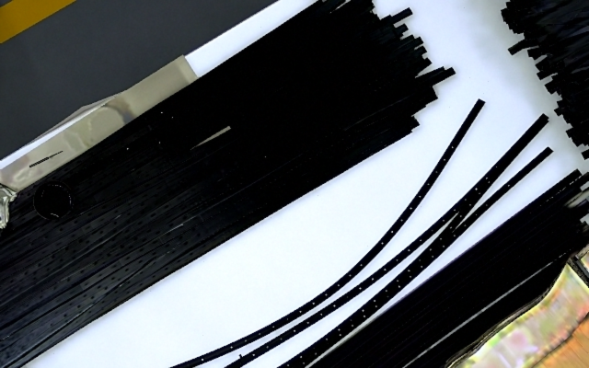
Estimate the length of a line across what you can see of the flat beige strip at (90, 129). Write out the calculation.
Actual span ≈ 36.6 cm
Edge pixels: (4, 184), (190, 67)
Span in the image = sqrt((190 - 4)^2 + (184 - 67)^2) = 220 px
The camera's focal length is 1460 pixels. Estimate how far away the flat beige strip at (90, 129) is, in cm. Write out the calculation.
Distance from the camera = focal length * actual span / span in the image = 1460 * 36.6 / 220 = 242.9 cm
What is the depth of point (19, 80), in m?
3.27
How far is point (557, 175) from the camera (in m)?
2.41
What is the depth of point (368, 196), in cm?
240.2
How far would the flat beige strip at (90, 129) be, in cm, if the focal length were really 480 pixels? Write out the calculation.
Distance from the camera = focal length * actual span / span in the image = 480 * 36.6 / 220 = 79.9 cm
